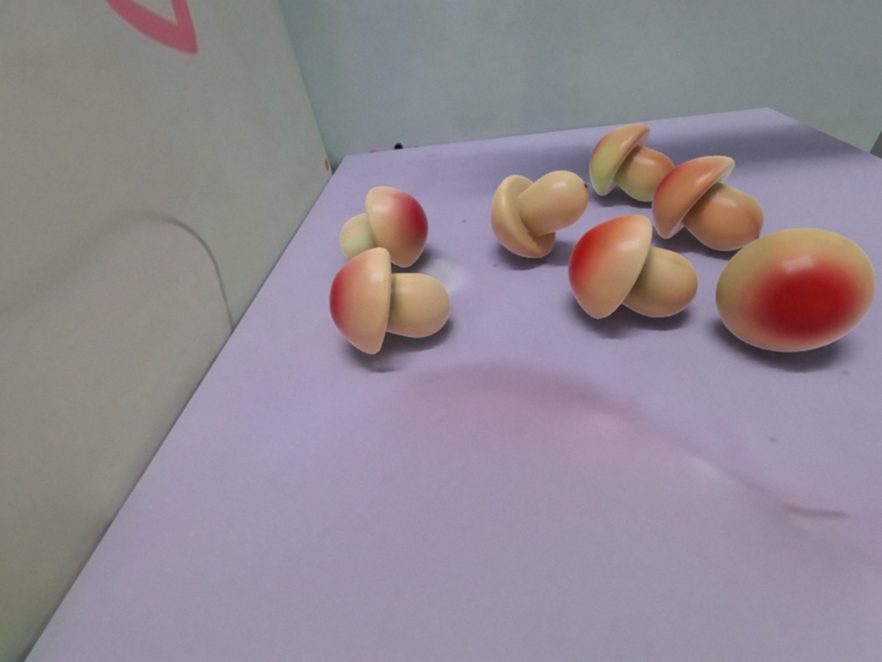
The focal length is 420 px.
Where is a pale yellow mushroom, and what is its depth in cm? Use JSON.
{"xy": [540, 202], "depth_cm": 30.1}
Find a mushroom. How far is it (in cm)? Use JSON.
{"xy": [616, 260], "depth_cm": 23.7}
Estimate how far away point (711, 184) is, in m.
0.291
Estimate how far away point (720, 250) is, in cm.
31.6
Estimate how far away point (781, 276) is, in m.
0.208
